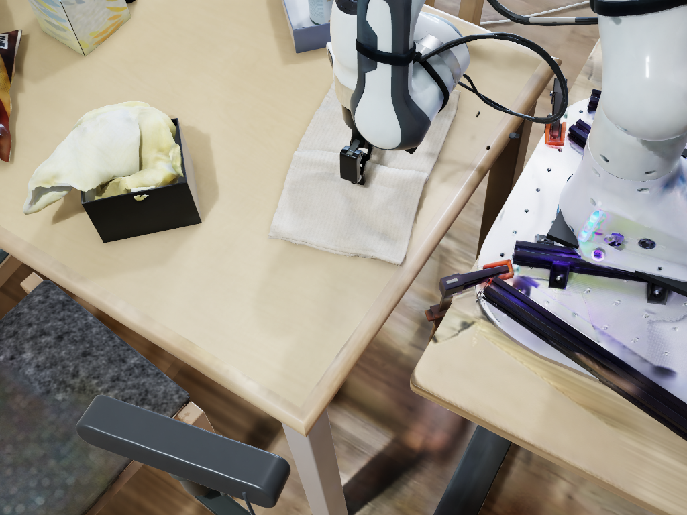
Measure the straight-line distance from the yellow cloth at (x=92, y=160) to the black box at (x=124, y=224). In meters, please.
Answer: approx. 0.11m
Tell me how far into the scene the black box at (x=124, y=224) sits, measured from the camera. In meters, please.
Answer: approx. 1.30m
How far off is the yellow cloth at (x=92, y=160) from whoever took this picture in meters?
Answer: approx. 1.25m
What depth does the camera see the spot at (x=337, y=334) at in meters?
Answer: approx. 1.23m
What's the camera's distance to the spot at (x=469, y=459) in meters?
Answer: approx. 1.83m
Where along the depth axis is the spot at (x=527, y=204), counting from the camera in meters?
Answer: approx. 1.25m
